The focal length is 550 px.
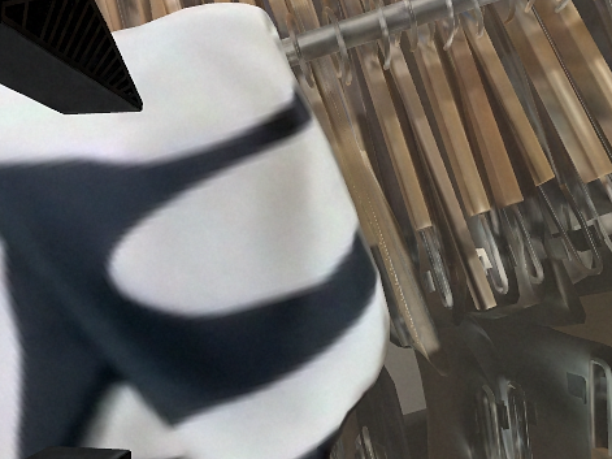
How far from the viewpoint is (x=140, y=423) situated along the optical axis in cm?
18.6

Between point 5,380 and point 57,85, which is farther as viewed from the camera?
point 5,380

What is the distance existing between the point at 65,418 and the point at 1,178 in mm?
89

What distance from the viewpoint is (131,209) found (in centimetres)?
19.2

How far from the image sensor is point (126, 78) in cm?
16.5

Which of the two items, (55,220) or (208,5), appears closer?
(55,220)

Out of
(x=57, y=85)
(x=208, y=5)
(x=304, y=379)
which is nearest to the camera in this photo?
(x=57, y=85)

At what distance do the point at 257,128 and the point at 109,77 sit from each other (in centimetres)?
5.3

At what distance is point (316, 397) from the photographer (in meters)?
0.183

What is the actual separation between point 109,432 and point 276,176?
10.3 centimetres

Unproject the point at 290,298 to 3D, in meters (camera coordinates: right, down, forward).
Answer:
(-0.005, 0.023, 0.183)

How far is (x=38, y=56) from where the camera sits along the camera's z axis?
0.130 metres

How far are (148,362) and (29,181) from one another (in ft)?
0.258

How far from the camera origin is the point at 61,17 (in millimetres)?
136

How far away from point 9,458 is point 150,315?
2.71 inches

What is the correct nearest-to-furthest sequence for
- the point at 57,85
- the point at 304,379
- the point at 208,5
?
1. the point at 57,85
2. the point at 304,379
3. the point at 208,5

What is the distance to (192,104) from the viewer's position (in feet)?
0.641

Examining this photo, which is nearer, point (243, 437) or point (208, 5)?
point (243, 437)

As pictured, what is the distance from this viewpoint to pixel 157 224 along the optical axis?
190 mm

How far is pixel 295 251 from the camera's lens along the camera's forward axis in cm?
18.5

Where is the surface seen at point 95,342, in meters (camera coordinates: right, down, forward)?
(-0.072, 0.039, 0.189)

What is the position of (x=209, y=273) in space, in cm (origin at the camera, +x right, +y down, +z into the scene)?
(-3.3, 1.5, 18.6)
